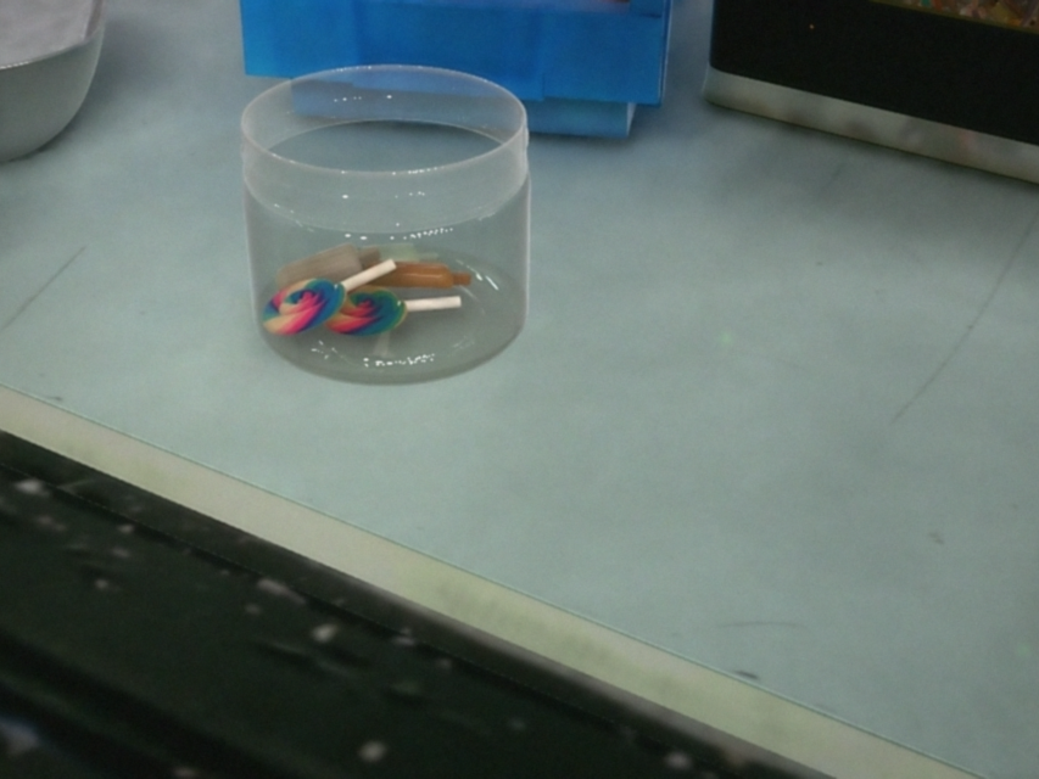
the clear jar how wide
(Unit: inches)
3.1
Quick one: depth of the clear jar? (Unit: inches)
16.0
